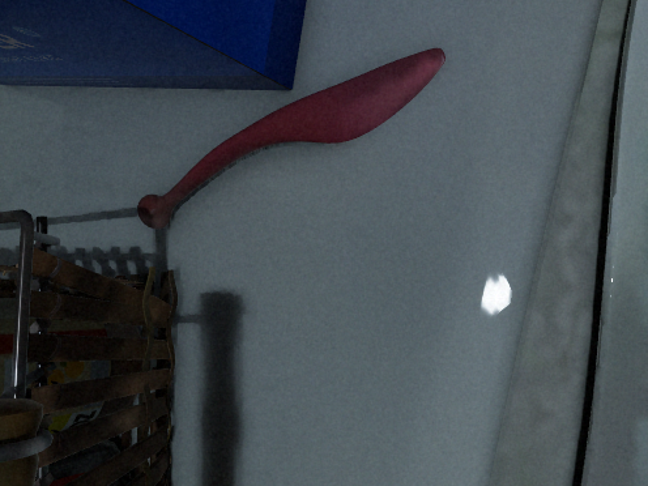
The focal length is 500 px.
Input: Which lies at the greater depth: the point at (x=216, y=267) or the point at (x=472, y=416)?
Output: the point at (x=216, y=267)
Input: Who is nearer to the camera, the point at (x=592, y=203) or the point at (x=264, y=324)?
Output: the point at (x=592, y=203)
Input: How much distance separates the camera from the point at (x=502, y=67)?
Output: around 186 mm
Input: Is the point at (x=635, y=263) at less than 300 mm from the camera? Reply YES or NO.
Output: YES
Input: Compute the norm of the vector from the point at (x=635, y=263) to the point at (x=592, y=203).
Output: around 27 mm
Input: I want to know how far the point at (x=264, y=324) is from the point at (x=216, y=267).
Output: around 42 mm
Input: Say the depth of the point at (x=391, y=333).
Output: around 201 mm
